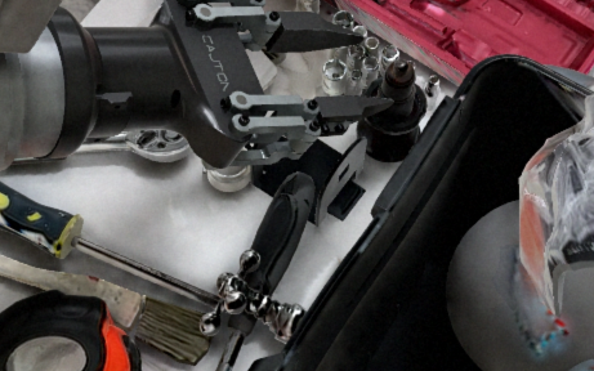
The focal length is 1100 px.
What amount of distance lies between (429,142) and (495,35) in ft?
0.712

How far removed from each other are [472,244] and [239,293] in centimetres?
13.4

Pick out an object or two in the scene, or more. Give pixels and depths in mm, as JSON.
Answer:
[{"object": "clear plastic bag", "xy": [571, 236], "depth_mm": 484}, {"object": "black tape measure", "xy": [31, 351], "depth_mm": 596}, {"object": "paint brush", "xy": [177, 335], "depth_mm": 636}]

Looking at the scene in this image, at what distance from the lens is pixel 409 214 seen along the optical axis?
0.552m

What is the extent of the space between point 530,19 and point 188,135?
30.2 cm

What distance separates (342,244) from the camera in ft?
2.199

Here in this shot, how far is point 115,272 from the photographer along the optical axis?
66.1cm

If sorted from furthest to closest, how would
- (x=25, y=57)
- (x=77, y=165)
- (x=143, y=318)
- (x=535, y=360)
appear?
(x=77, y=165)
(x=143, y=318)
(x=535, y=360)
(x=25, y=57)

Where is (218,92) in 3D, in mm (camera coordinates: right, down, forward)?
(-38, -45, 531)

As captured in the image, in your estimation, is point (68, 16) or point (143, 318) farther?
point (143, 318)

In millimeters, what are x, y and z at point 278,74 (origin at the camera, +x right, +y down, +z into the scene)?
(-12, -72, 716)

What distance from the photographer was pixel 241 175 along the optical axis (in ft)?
2.195

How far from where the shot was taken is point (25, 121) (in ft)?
1.529

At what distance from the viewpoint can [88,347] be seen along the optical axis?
1.947 ft

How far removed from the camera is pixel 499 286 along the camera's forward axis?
21.50 inches

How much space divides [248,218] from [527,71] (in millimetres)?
206

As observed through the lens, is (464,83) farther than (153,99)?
Yes

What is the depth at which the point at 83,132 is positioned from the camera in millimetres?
484
